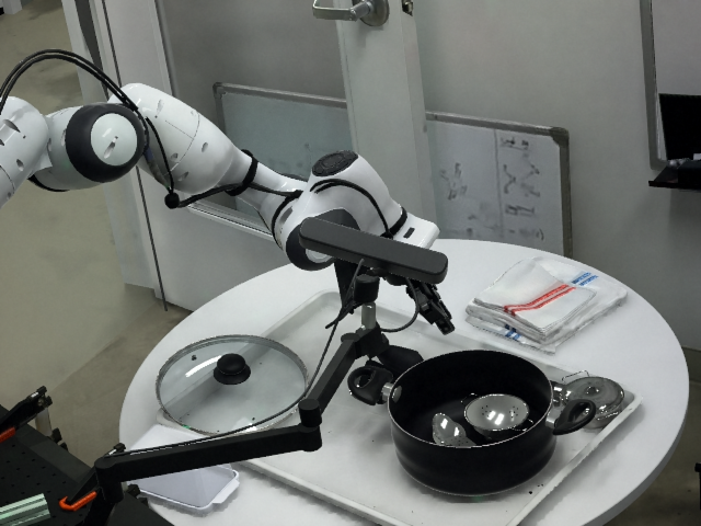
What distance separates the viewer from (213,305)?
312.2cm

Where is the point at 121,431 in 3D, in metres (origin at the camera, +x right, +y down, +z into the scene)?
(-0.365, 0.267, 2.832)

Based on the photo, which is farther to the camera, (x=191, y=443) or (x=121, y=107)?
(x=121, y=107)

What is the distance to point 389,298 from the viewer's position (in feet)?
10.083

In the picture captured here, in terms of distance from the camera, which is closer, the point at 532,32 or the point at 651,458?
the point at 651,458

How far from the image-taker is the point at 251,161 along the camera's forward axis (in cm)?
262.5

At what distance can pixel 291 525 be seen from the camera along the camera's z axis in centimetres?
258.3

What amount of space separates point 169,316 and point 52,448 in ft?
6.287

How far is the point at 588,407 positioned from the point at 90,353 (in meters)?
2.052

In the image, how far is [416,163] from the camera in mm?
3651

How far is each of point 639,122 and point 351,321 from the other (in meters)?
0.979

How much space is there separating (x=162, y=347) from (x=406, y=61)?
86.2 centimetres

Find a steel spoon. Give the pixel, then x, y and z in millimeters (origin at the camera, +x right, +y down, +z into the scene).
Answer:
(443, 425), at (140, 247, 2703)

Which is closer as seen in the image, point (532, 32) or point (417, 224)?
point (417, 224)

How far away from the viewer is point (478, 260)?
10.323 feet

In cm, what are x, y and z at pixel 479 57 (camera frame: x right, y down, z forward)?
(27.6, -44.1, 382.7)

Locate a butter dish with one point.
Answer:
(211, 505)

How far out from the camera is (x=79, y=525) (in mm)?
2381

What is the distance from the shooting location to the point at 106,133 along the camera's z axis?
2.311 meters

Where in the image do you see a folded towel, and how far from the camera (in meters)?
(540,297), 2.954 meters

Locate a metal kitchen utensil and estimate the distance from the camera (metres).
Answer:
(505,425), 2.711 metres

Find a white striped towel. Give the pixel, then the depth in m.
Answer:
(562, 271), 3.041 m
